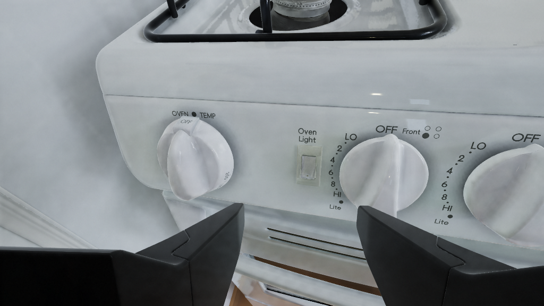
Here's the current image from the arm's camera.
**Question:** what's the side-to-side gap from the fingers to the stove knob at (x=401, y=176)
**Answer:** Right: 0.062 m.

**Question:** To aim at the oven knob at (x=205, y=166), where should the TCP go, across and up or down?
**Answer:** Left: 0.062 m, up: 0.001 m.

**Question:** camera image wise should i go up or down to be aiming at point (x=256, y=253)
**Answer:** Down.

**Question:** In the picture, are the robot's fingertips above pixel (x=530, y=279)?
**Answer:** Yes.

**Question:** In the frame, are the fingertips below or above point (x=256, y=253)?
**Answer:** Above.

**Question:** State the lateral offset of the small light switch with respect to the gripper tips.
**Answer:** Right: 0.009 m.

